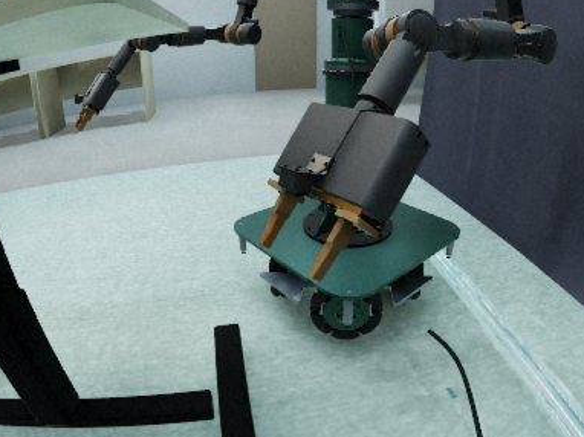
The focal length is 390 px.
From where the picture was taken, the surface at 48,295 is about 1.20 meters away.
Going straight from the surface at 58,411 to the surface at 402,48 covers 0.84 meters.
The straight-line distance between the surface at 491,133 and the surface at 532,106 is 0.27 meters.
In camera coordinates, the surface at 253,207 has a depth of 1.81 meters.
The surface at 48,295 and the surface at 202,231 sit about 0.69 meters from each other.
The surface at 202,231 has a depth from the camera of 1.61 meters.
